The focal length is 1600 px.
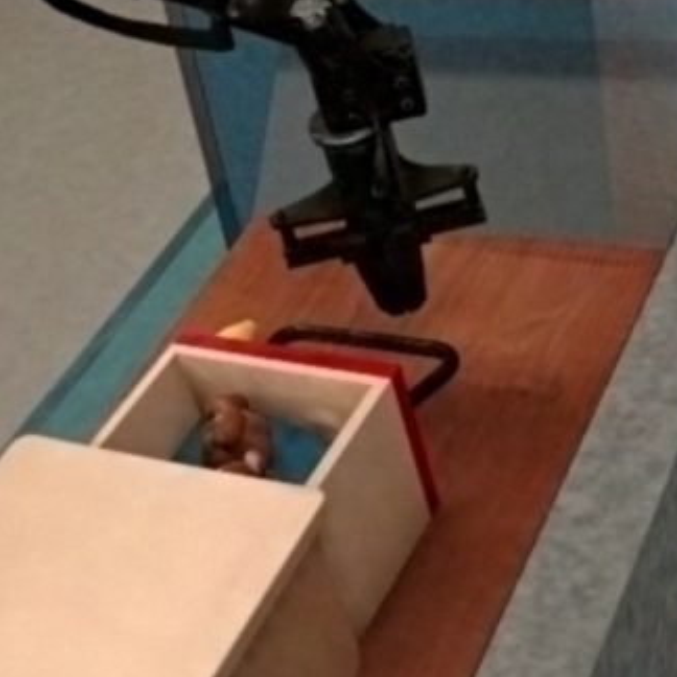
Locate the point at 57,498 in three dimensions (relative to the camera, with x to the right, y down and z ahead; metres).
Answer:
(-0.112, 0.064, 0.648)

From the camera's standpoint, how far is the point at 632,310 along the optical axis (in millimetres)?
814

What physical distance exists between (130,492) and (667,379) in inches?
14.02

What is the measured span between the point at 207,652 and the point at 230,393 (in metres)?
0.17

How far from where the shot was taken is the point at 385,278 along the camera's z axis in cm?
77.2

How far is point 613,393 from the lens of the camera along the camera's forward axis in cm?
32.2

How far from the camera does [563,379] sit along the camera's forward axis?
78.6 centimetres

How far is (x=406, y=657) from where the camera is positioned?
674 millimetres

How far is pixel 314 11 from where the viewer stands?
2.231ft

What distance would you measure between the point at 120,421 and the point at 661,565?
431 millimetres

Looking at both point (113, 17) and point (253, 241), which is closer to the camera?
point (113, 17)

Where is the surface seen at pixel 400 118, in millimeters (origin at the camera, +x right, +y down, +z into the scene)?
(28, -99, 717)

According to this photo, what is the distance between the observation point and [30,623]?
1.960 ft

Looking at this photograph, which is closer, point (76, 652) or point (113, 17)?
point (76, 652)

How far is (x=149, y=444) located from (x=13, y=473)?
0.246 ft

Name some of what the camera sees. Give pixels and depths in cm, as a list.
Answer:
- drawer (366, 393): 67.8 cm
- wooden box (205, 629): 57.3 cm

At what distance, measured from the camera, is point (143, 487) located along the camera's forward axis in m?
0.64
